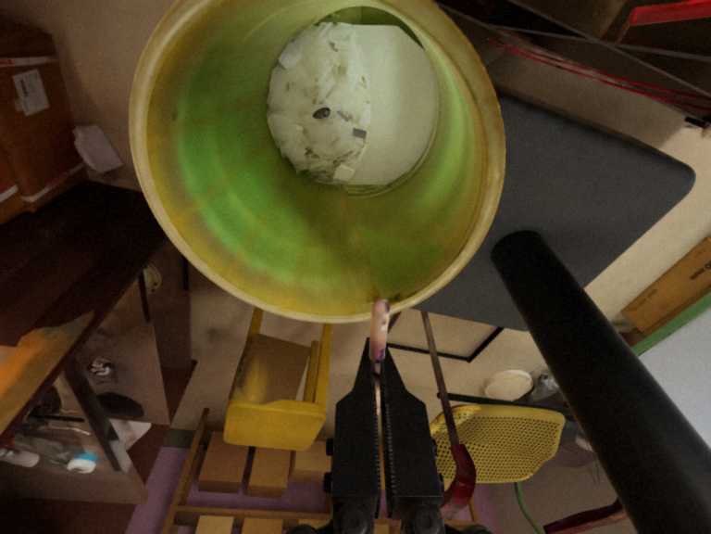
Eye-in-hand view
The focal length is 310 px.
Depth-wise, which is further back, pixel x=274, y=158 or pixel x=440, y=16? -> pixel x=274, y=158
So how far away from us is pixel x=530, y=267 in this picture, in inches? -> 26.6
I'd like to know the distance between pixel x=440, y=16 and pixel x=318, y=187. (Unit: inches) -> 14.2
Who is nearer to the camera, pixel x=318, y=187 or pixel x=510, y=261? -> pixel x=318, y=187
